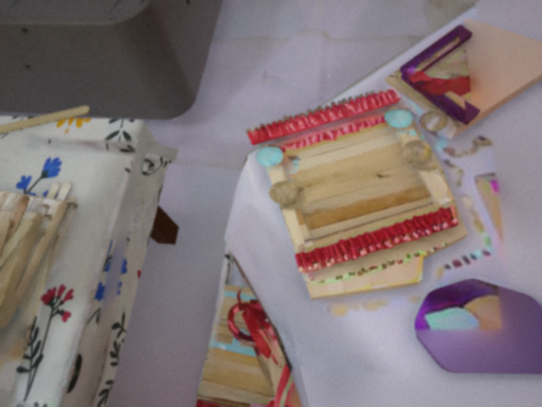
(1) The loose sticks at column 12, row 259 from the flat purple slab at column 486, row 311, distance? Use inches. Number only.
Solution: 15.1
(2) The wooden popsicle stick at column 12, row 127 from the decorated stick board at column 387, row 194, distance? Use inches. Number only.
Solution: 16.9
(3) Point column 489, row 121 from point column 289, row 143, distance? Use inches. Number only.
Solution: 6.5
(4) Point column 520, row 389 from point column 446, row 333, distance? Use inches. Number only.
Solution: 2.0
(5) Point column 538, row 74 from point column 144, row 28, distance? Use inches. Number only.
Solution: 16.7
